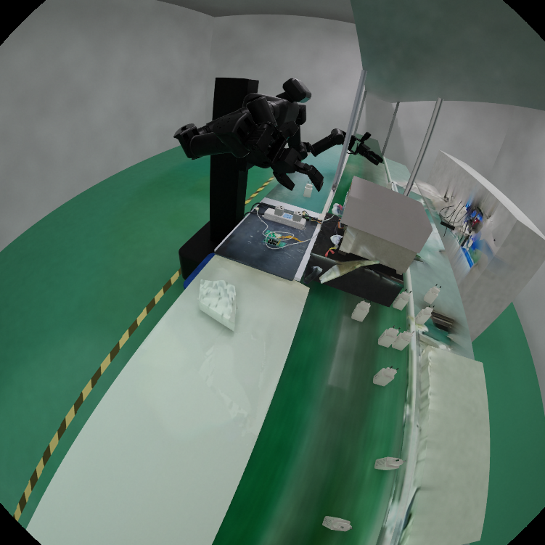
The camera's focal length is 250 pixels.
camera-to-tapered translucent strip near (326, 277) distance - 0.765 metres
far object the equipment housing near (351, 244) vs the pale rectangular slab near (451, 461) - the equipment housing
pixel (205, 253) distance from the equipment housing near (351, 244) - 1.003 metres
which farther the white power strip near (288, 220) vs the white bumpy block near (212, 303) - the white power strip
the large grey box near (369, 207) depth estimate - 0.647 metres
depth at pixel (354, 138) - 1.302 metres
